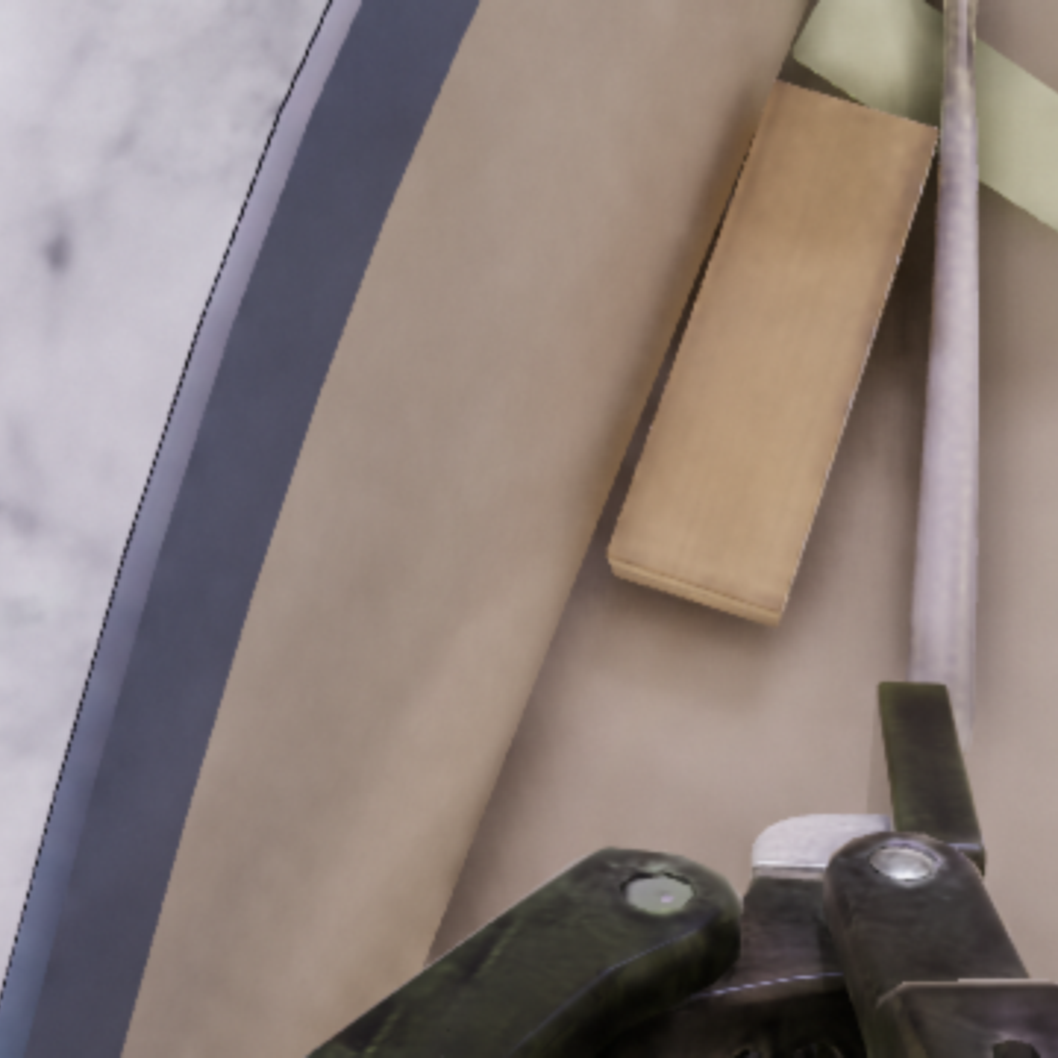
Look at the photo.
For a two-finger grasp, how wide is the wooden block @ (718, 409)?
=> 0.026 meters or so.
